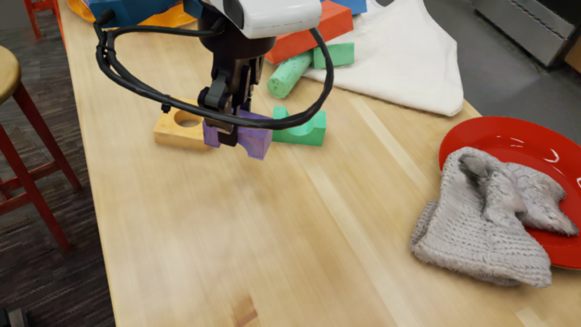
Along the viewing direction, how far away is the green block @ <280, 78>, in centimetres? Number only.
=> 62.9
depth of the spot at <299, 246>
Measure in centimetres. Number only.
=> 48.4
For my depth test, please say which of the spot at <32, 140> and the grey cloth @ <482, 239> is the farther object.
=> spot at <32, 140>
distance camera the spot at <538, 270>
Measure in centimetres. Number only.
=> 44.3
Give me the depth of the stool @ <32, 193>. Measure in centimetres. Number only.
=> 124.1
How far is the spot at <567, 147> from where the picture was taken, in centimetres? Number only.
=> 61.8
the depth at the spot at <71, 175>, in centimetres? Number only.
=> 156.1
